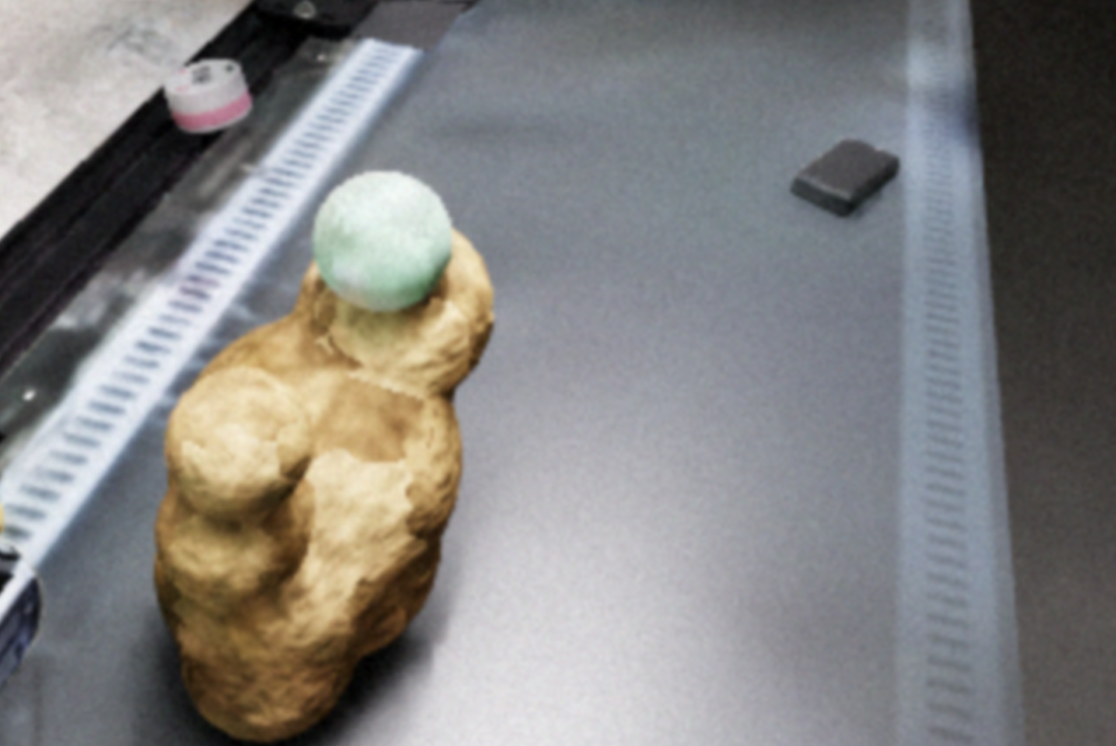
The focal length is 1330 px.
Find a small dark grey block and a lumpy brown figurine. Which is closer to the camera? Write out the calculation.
Small dark grey block: at (841, 176), depth ≈ 79.8 cm
Lumpy brown figurine: at (274, 471), depth ≈ 37.9 cm
Compare the depths: 37.9 < 79.8
Closer to the camera: lumpy brown figurine
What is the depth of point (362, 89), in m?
0.859
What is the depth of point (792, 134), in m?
0.867
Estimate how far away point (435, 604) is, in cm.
52.6
